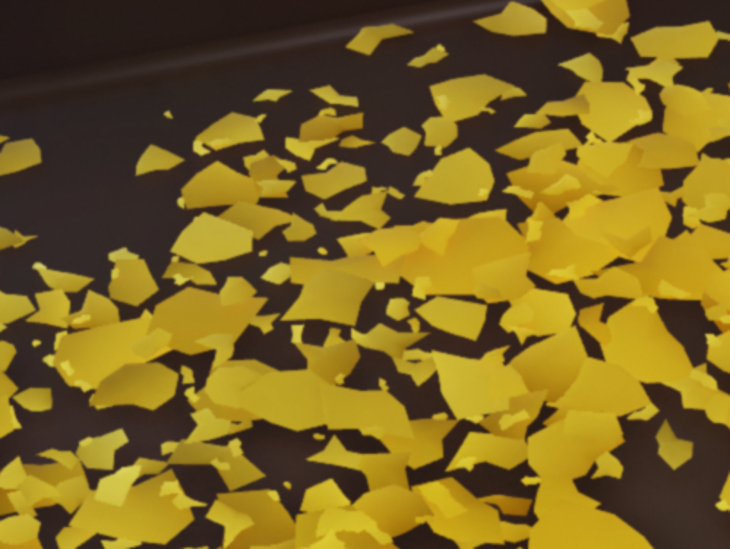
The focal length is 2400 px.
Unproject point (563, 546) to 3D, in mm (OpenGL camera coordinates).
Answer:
(21, -29, -257)

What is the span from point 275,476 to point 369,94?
0.256 feet

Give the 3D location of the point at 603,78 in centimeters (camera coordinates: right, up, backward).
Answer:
(3.3, 2.7, -33.7)

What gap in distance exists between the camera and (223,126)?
1.081 ft

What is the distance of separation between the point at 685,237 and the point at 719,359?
25 millimetres

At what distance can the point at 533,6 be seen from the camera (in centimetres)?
35.1

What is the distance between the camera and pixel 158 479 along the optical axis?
0.271 metres

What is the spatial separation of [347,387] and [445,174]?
0.043 meters

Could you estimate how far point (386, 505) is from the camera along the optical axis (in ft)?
0.863

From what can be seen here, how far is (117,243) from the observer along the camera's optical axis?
0.312m

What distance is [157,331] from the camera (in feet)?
0.962

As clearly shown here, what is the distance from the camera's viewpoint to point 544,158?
31.8 cm

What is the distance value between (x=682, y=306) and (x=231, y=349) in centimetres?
5.6

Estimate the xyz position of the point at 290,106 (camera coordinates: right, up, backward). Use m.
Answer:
(-0.010, 0.023, -0.335)

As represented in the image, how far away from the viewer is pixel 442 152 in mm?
324

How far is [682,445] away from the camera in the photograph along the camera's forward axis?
27.2 centimetres
